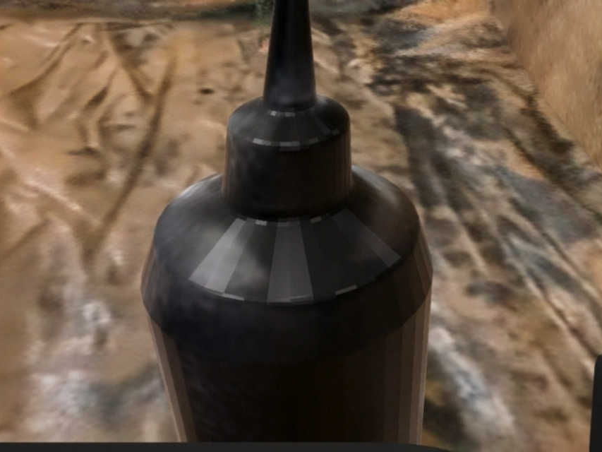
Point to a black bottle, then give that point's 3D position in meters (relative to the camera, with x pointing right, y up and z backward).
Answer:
[297,312], at (-0.001, -0.013, -0.119)

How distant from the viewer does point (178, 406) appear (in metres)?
0.141

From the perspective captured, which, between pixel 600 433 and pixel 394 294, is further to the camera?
pixel 394 294

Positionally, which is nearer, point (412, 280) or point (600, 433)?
point (600, 433)

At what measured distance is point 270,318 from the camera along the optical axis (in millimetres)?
119

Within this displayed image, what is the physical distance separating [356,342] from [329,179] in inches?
1.03

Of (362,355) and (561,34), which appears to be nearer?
(362,355)

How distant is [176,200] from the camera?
139mm

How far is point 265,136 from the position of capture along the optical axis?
11.8 centimetres

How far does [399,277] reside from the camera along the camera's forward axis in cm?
12.6

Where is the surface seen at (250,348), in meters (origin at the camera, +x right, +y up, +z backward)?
(-0.008, -0.019, -0.121)

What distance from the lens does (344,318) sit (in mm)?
121

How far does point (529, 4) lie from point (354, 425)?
362mm

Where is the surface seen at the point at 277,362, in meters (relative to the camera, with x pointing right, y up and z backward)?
(-0.004, -0.021, -0.121)

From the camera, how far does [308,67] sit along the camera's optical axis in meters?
0.117

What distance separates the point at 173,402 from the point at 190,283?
3.1 centimetres

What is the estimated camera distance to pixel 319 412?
129mm
